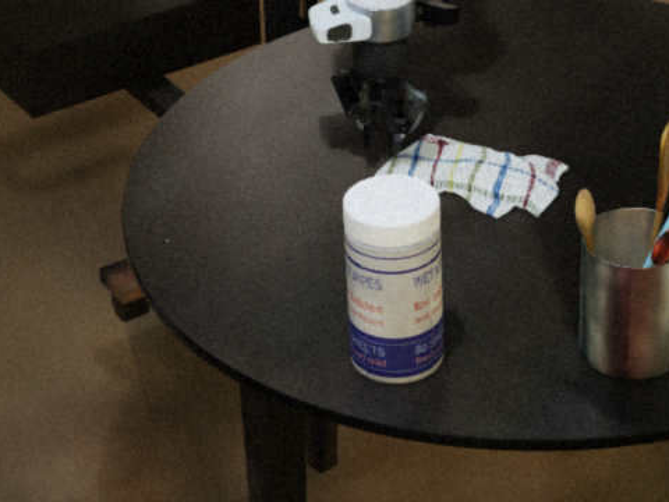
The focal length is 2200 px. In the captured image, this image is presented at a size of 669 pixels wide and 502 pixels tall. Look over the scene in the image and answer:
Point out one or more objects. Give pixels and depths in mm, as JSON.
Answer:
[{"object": "white checkered cloth", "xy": [535, 187], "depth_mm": 2808}, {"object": "wooden spoon", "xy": [584, 226], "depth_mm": 2438}, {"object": "red utensil", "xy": [661, 253], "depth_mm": 2389}]

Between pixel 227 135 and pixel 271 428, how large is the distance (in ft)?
1.678

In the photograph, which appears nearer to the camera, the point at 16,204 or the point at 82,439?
the point at 82,439

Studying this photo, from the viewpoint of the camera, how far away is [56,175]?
4358 mm

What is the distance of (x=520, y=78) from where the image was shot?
3.073 metres

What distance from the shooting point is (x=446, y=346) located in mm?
2560

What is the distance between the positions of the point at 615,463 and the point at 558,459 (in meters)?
0.092

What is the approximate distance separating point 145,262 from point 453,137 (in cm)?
48.1

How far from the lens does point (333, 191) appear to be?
2849 millimetres

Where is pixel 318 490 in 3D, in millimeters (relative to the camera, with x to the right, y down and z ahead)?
(-26, 383, 3527)

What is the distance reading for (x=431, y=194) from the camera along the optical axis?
7.986 ft

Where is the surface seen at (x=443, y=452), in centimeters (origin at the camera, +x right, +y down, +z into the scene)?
(17.9, 32.9, 359.3)

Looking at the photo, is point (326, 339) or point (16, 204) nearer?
point (326, 339)

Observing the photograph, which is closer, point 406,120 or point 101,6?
point 406,120

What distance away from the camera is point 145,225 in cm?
280.1

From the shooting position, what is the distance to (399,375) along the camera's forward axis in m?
2.495

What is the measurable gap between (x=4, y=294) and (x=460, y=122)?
1.318 metres

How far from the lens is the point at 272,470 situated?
266.3cm
